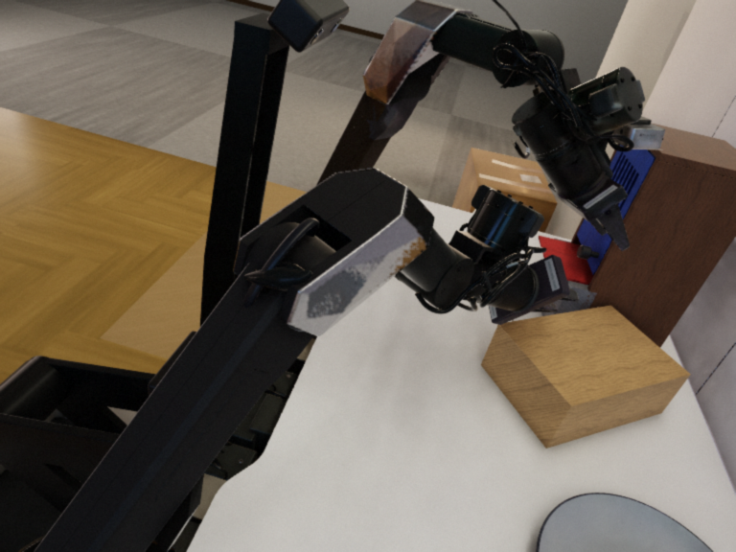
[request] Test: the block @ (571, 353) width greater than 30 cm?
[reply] no
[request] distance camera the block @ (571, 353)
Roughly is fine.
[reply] 71 cm, roughly.
